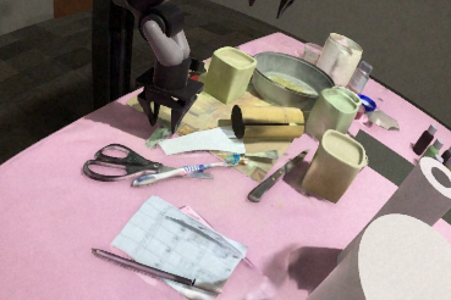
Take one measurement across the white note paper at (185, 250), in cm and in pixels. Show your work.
Physical span ≈ 16.0 cm
Opposite edges: (129, 219), (230, 275)
Span in the image = sqrt((230 - 129)^2 + (275 - 219)^2) = 115 px
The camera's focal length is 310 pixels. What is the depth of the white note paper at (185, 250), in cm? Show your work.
Depth = focal length * physical span / span in the image = 310 * 16.0 / 115 = 43.1 cm
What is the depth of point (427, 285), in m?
0.20
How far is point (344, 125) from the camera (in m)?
0.62
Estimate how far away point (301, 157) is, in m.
0.60
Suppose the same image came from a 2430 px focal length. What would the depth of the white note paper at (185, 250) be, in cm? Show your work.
Depth = focal length * physical span / span in the image = 2430 * 16.0 / 115 = 338.1 cm
